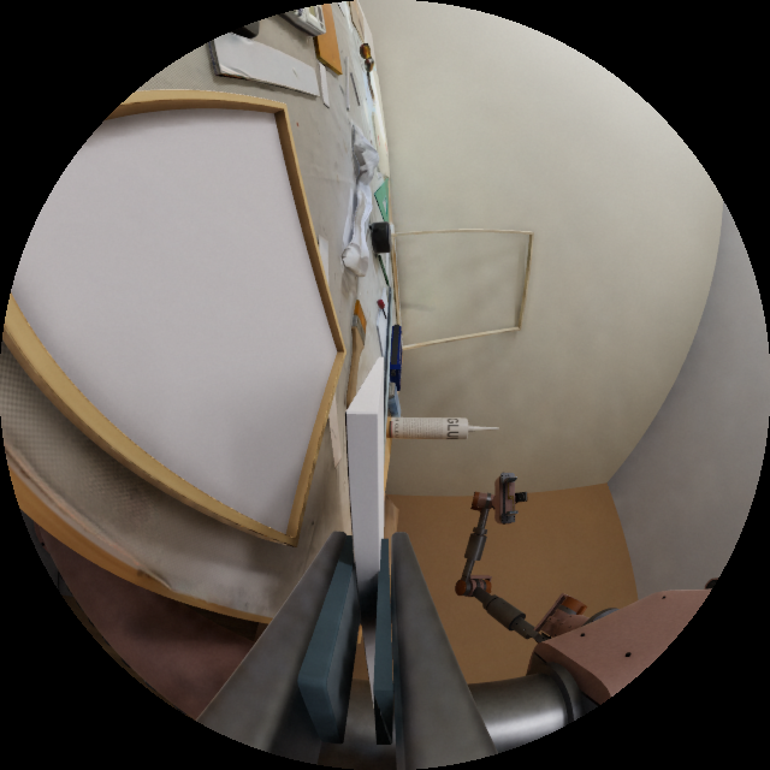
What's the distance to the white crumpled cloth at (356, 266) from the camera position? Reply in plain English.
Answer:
The white crumpled cloth at (356, 266) appears at a camera distance of 32.6cm.
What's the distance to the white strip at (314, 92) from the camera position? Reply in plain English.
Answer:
The white strip at (314, 92) appears at a camera distance of 15.0cm.
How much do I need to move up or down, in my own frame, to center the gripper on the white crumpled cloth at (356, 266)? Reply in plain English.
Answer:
Relative to where the jaws point in the wrist view, the white crumpled cloth at (356, 266) is 23.6cm up.
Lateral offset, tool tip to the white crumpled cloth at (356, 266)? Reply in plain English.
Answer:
To be in line with the white crumpled cloth at (356, 266), the fingertips should slide 3.4cm to the left.
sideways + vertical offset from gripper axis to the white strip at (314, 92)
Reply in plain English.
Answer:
To line the gripper up with the white strip at (314, 92) in its own frame, it should move 7.1cm to the left and 36.6cm up.
